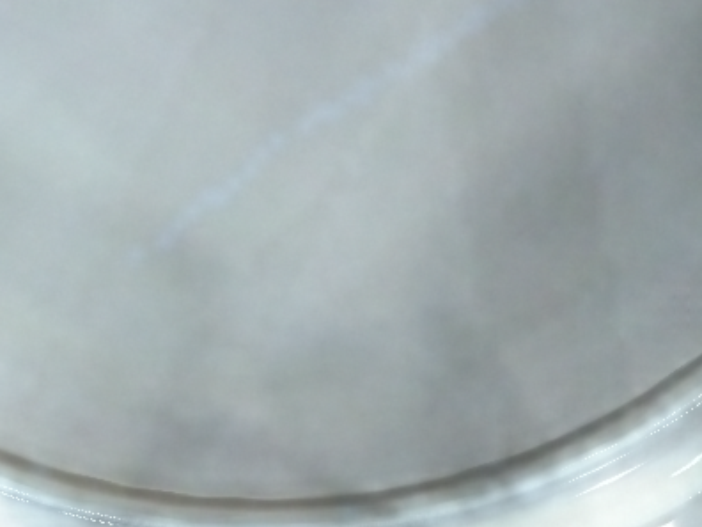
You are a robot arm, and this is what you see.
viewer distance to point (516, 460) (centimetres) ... 10.9
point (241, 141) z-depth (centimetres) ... 11.0
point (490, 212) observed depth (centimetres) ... 11.0
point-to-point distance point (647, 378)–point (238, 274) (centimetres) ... 3.5
